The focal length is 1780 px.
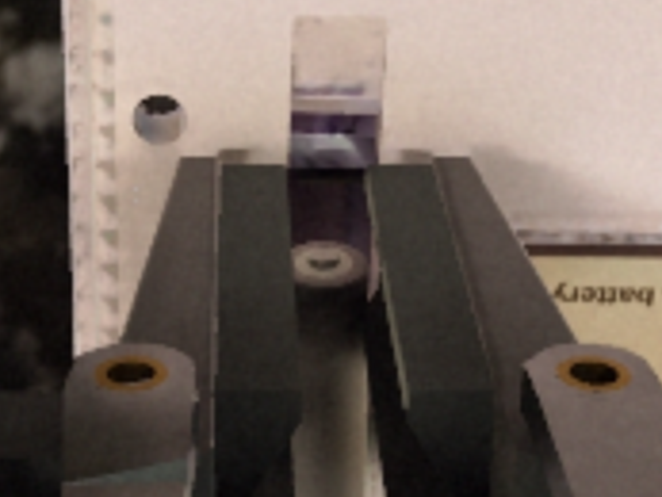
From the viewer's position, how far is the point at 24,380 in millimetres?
274

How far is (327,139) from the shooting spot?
222mm

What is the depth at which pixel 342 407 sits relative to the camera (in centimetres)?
20.9

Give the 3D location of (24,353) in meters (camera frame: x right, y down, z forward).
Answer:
(-0.047, 0.016, 0.272)

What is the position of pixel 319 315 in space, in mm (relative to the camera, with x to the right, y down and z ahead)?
(-1, 7, 202)

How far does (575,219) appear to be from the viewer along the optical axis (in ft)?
0.725

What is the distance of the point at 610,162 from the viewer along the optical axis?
0.712 ft

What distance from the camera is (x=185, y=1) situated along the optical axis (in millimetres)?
203

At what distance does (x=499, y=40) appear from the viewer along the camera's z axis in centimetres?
20.8

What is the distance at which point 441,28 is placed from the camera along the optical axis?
207 millimetres

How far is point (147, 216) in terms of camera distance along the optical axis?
0.218 m

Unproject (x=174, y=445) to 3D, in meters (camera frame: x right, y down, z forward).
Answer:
(-0.012, 0.015, 0.134)
